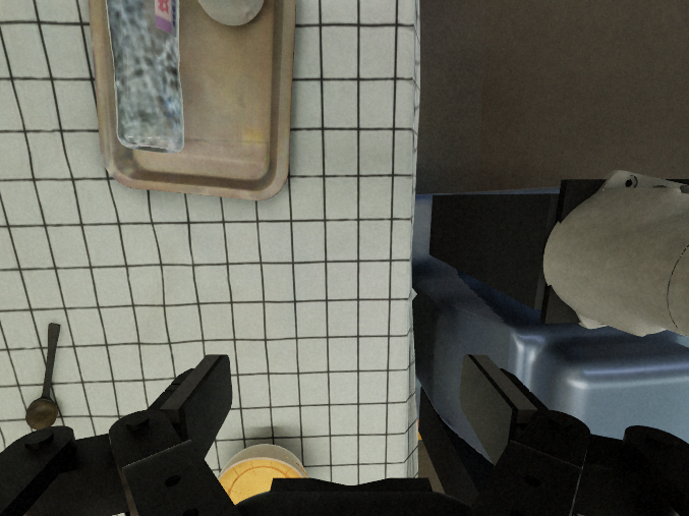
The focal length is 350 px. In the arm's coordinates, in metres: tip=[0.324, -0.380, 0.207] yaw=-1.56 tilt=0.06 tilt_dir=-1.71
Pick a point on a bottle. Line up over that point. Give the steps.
Bottle: pixel (159, 86)
Where the gripper would land: (327, 254)
Offset right in the picture: about -0.145 m
Offset up in the picture: about 0.158 m
Picture right, in the arm's axes = (cos(yaw), sin(yaw)) = (cos(-1.56), sin(-1.56)) = (0.011, -1.000)
Picture up, in the arm's axes = (-sin(yaw), cos(yaw)) = (1.000, 0.011)
Move = offset right * picture right + offset up * picture up = -0.145 * (0.011, -1.000) + 0.158 * (1.000, 0.011) = (0.156, 0.147) m
New position = tip + move = (0.324, -0.380) + (0.156, 0.147) = (0.480, -0.233) m
Length of the move = sqrt(0.156^2 + 0.147^2) = 0.214 m
Lined up before moving (within 0.02 m)? 0.214 >= 0.02, so no
